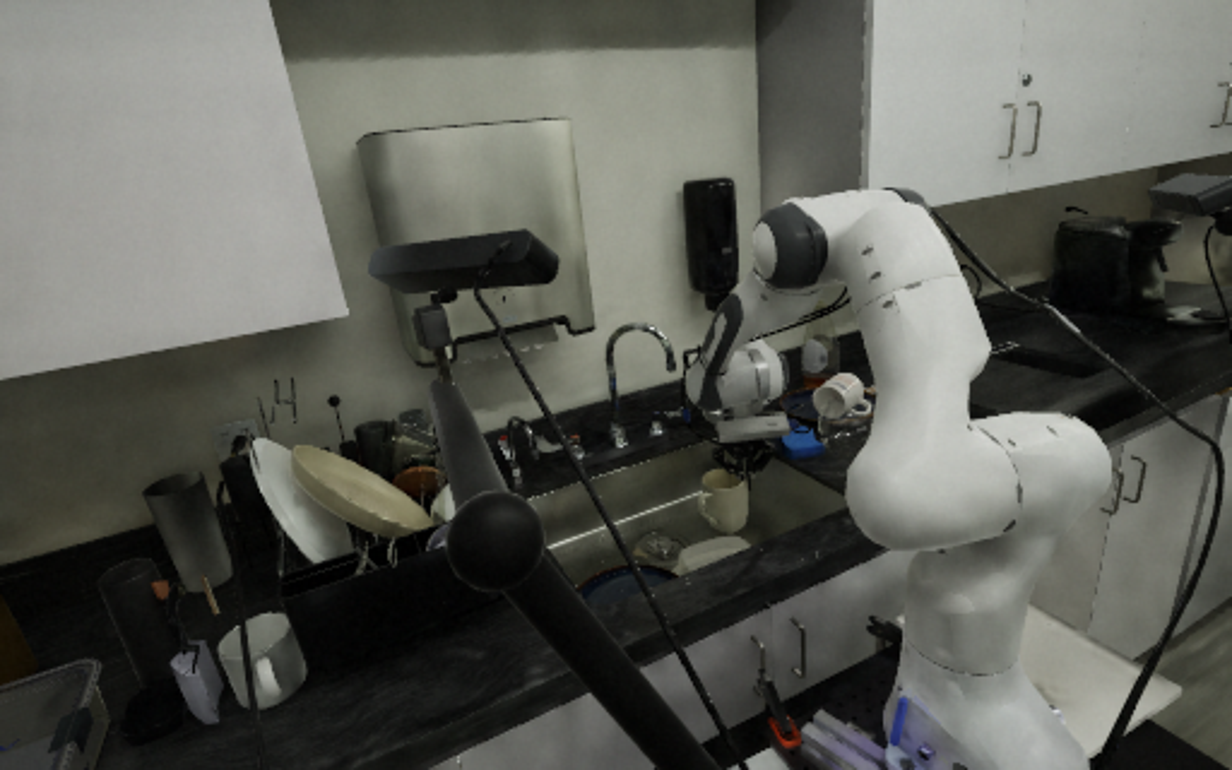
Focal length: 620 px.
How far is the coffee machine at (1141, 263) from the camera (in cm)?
171.7
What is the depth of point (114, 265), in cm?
72.3
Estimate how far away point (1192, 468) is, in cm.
149.6
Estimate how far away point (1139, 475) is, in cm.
138.3
